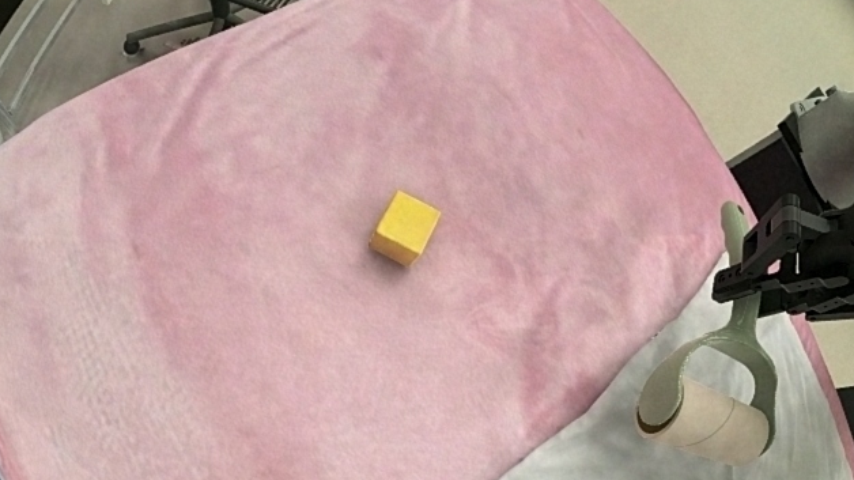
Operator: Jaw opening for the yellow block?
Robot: 1.2 in
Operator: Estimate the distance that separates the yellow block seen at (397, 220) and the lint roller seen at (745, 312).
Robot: 9.5 in
